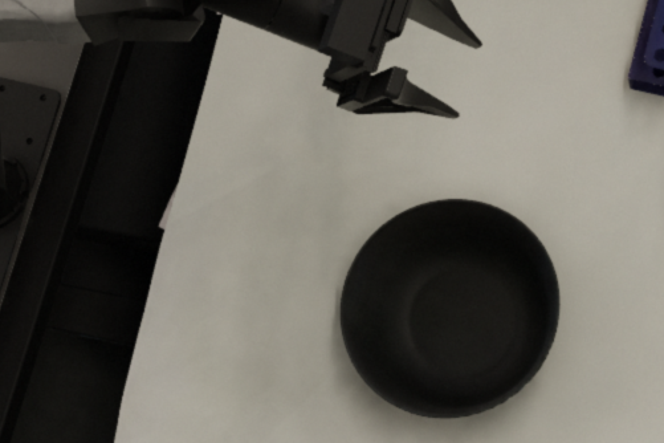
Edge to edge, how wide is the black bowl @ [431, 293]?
17 cm
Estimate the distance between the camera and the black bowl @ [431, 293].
148 cm
